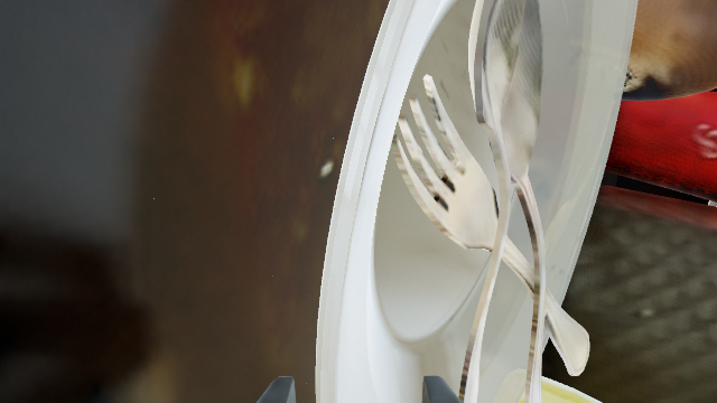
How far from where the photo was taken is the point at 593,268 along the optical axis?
35.3 centimetres

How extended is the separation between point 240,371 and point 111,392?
32 millimetres

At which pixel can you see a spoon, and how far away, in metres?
(487, 66), 0.164 metres

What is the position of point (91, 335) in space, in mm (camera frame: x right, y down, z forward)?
(-39, 20, 92)

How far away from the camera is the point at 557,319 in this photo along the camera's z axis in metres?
0.246

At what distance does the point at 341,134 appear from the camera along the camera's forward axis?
136 mm

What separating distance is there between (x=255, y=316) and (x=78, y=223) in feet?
0.160

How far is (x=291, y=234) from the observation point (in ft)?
0.424

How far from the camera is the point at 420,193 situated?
16.1 centimetres

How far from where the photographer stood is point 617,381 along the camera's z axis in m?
0.357

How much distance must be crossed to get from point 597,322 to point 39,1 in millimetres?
347

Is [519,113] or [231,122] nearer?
[231,122]

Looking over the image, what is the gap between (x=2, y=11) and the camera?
7.0 centimetres

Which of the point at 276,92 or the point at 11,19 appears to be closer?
the point at 11,19

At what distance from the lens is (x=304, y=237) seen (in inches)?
5.26

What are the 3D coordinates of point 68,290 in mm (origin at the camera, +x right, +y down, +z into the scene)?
(-40, 12, 86)

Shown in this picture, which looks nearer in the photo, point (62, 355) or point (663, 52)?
point (62, 355)

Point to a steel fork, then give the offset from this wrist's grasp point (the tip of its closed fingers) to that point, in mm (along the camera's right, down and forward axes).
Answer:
(475, 223), offset (35, -29, 79)

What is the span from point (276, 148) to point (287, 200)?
0.012 metres
